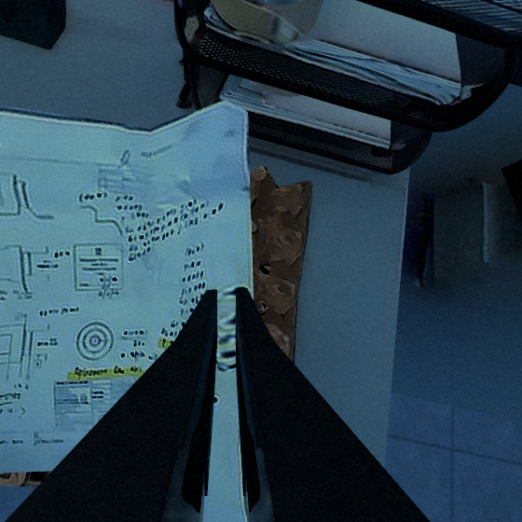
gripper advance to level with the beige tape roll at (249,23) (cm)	16.6
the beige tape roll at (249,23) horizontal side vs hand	right
